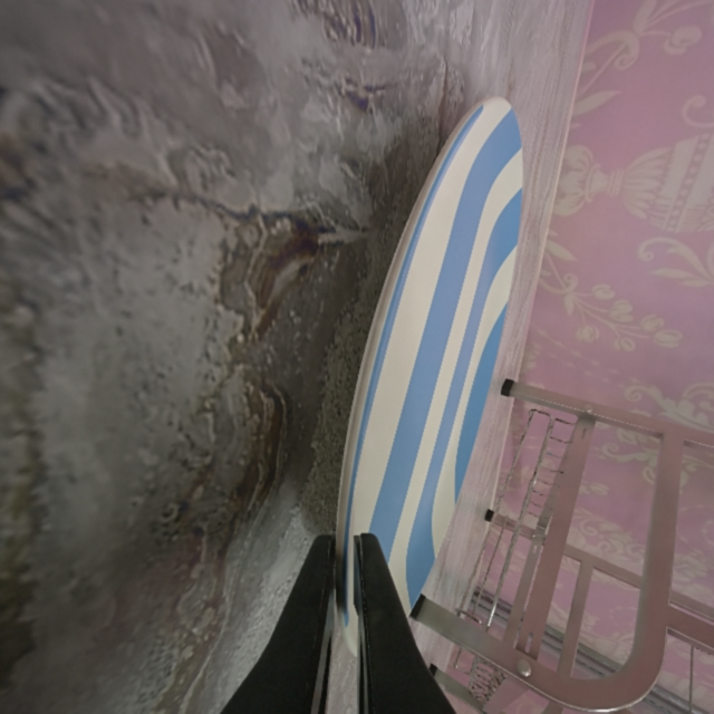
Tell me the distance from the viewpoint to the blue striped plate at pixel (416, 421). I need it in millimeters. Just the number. 142
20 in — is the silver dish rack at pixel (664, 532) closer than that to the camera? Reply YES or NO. YES
